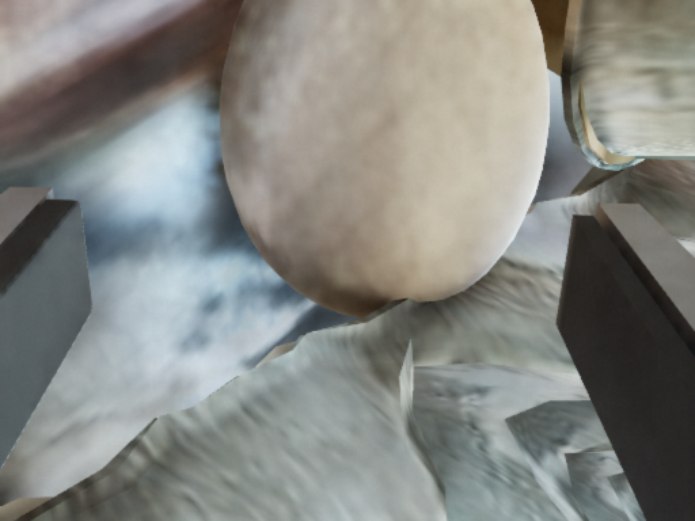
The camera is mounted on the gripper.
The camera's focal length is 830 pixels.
**Question:** Which has the lower depth value, pixel [439, 437] or pixel [224, 19]?
**Answer:** Pixel [224, 19].

**Question:** Tell me how far into the scene pixel [447, 153] sits, measured from the camera. Use inches.
**Answer:** 3.4 inches.

**Question:** Distance of pixel [501, 155] from the lens (inches)?
**Answer:** 3.6 inches.

**Question:** From where this photo was taken, how far away is pixel [239, 356] (inches)?
**Answer:** 5.6 inches.

**Question:** How far back from the lens is pixel [177, 2] (inches)?
**Answer:** 3.6 inches.

